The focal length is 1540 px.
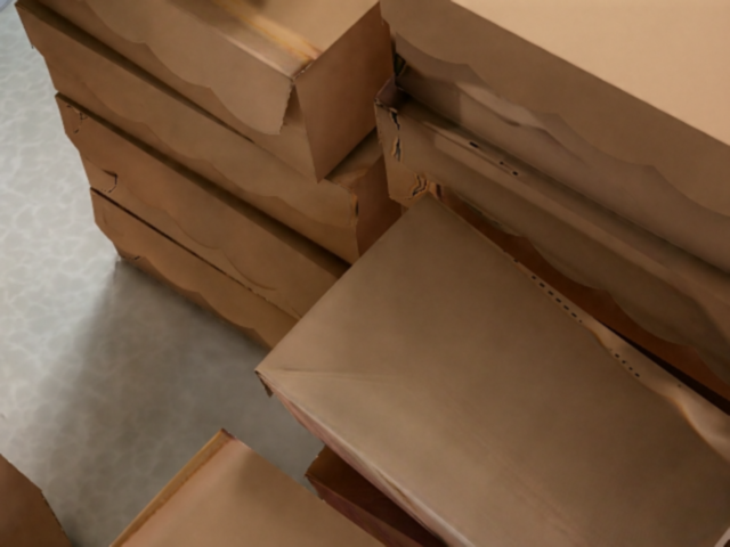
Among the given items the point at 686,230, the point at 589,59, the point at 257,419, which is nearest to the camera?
the point at 589,59

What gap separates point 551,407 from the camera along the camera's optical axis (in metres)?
0.59

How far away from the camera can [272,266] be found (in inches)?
30.22

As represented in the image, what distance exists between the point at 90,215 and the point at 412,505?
422 millimetres

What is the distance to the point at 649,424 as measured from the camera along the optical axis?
1.909 feet

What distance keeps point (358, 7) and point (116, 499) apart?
347 millimetres

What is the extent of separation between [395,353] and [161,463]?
0.30m

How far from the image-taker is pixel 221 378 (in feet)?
2.91

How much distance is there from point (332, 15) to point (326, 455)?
0.20m

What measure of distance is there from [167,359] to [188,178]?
0.15 metres

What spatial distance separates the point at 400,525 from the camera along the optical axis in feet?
2.22

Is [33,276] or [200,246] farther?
[33,276]

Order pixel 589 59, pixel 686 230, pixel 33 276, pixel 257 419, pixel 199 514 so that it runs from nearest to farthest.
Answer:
pixel 589 59 → pixel 686 230 → pixel 199 514 → pixel 257 419 → pixel 33 276

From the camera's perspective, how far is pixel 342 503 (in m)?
0.69

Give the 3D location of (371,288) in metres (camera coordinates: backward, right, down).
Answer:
(-0.615, 0.002, 0.006)

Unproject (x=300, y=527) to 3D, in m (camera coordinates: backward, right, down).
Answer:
(-0.601, -0.025, 0.099)

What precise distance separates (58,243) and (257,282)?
0.696ft

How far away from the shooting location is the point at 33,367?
0.90 metres

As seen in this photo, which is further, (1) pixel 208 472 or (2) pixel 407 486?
(1) pixel 208 472

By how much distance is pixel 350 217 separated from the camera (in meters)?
0.70

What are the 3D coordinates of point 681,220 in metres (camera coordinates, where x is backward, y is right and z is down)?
(-0.561, 0.115, -0.019)

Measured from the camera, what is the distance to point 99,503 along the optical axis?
2.802 ft

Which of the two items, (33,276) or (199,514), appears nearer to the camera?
(199,514)
